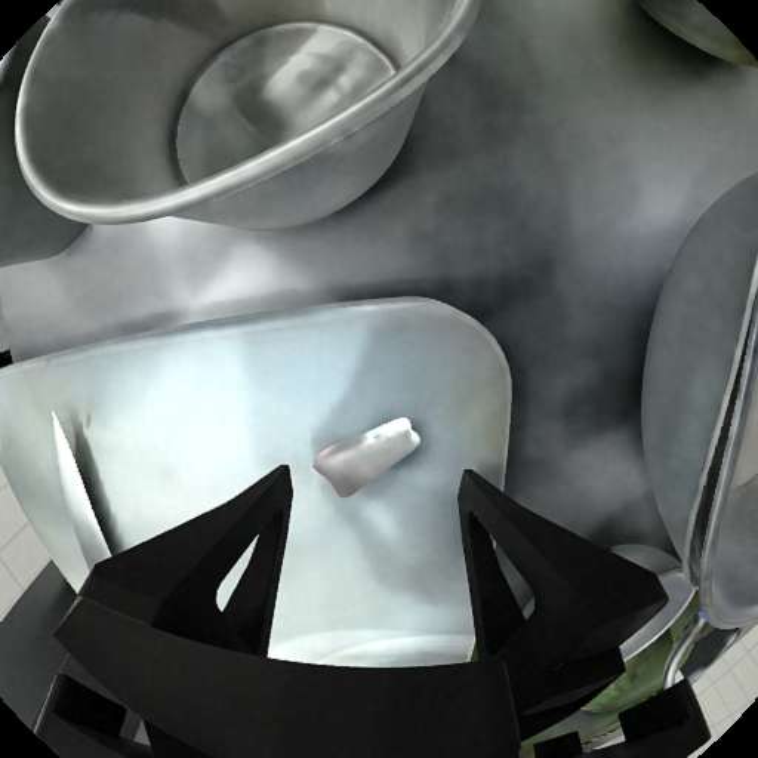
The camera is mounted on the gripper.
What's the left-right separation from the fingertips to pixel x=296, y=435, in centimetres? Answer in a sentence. Centering the tool tip on pixel x=296, y=435 calls for a sideways translation of 3.0 cm left.
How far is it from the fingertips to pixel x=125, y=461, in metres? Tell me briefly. Straight-line range from the fingertips to pixel x=125, y=461: 0.122 m.
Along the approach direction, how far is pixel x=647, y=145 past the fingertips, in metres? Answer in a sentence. The approach depth from the fingertips to pixel x=647, y=145 is about 0.064 m.
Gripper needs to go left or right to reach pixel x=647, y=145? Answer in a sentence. Compared with the jaws, pixel x=647, y=145 is off to the right.
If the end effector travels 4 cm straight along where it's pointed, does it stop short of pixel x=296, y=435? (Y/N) N
